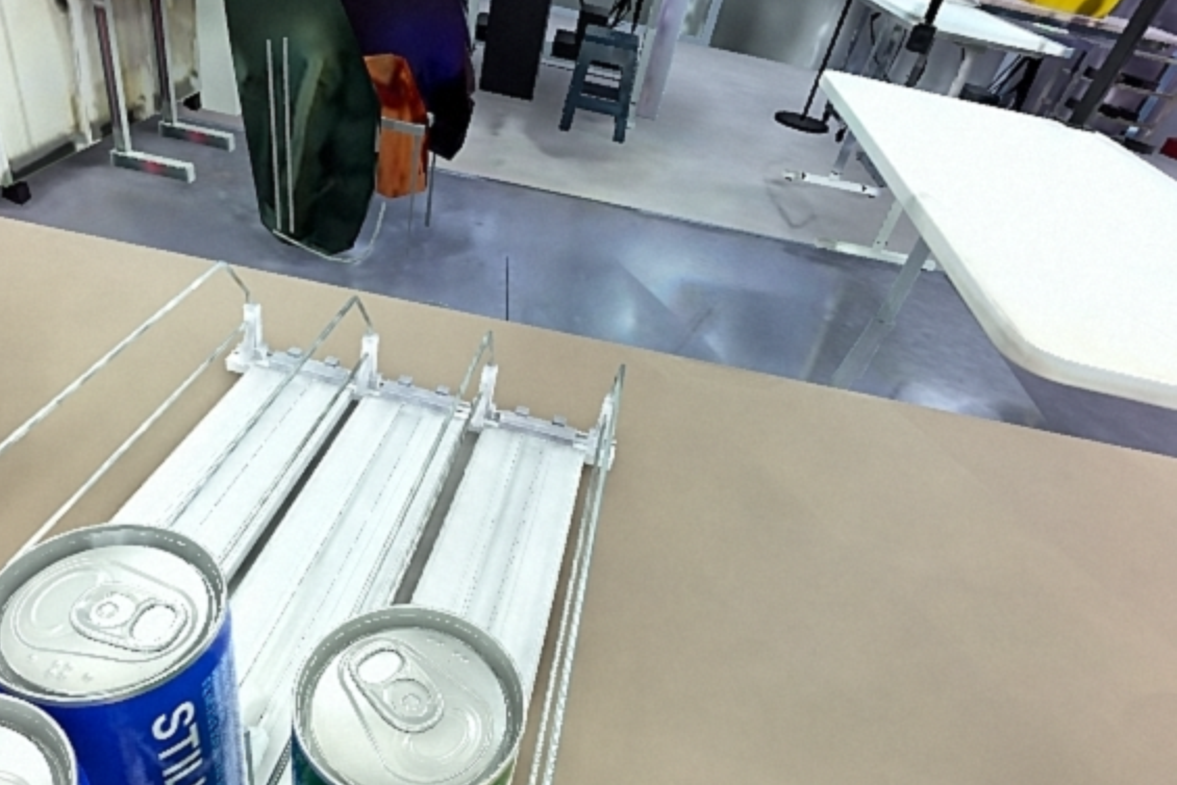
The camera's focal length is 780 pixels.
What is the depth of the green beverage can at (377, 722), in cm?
16.7
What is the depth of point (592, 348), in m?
0.590
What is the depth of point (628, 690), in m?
0.357
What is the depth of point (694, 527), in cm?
45.2
